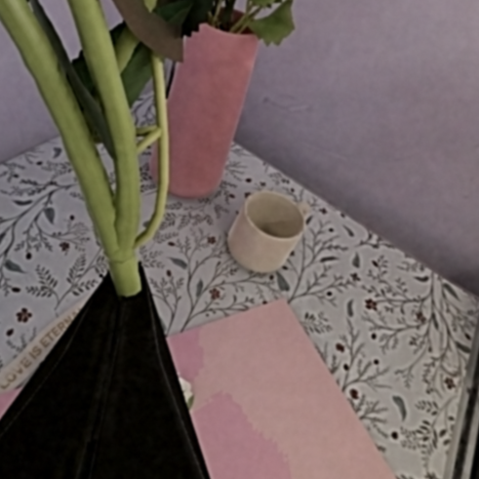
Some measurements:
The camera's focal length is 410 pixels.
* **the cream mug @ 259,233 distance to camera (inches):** 21
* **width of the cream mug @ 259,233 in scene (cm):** 9
